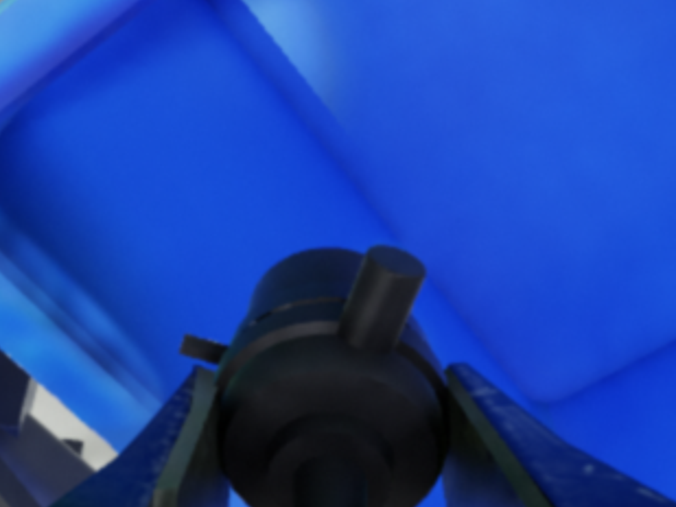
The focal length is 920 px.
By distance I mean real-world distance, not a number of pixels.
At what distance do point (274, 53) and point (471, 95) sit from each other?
112 mm

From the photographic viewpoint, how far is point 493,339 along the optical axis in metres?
0.607

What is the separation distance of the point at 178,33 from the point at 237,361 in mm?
309

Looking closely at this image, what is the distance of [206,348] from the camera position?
0.456 ft

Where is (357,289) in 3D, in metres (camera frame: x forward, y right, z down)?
(0.123, 0.002, 0.005)

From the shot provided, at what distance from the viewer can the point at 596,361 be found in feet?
2.046

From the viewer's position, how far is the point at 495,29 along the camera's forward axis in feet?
1.631

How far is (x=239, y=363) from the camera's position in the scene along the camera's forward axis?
0.130 m

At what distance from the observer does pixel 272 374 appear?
4.86 inches

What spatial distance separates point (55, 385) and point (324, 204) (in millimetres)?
247

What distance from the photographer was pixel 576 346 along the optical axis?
616 millimetres

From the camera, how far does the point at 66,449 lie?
70.0cm

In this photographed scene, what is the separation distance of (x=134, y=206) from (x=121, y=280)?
0.123ft

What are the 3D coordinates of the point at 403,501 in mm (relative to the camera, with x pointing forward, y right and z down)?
(132, 9, 35)

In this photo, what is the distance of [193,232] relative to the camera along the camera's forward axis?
321 millimetres

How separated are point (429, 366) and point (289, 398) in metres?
0.021

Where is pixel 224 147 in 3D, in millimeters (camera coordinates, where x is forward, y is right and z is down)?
(389, -49, -45)
